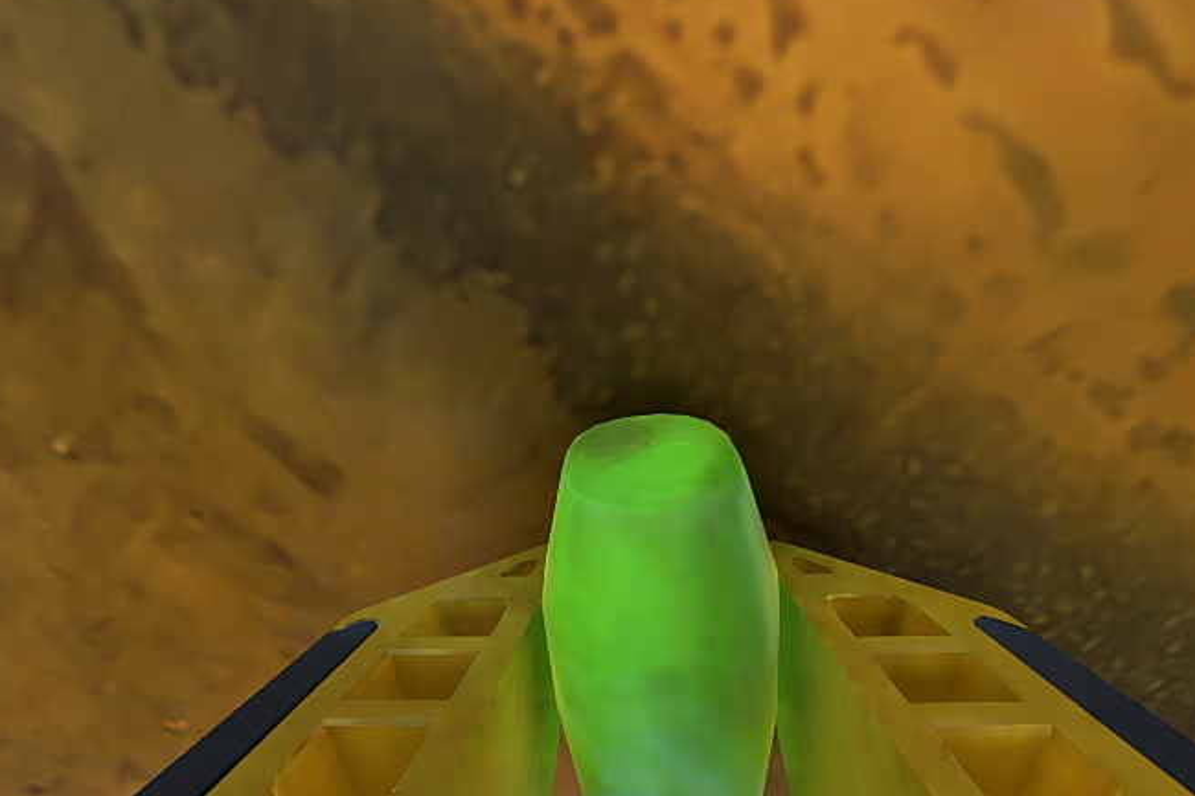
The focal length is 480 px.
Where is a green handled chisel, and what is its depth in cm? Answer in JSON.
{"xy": [644, 618], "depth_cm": 5.5}
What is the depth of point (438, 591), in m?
0.071
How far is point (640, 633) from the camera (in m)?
0.055
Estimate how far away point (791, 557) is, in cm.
7.9
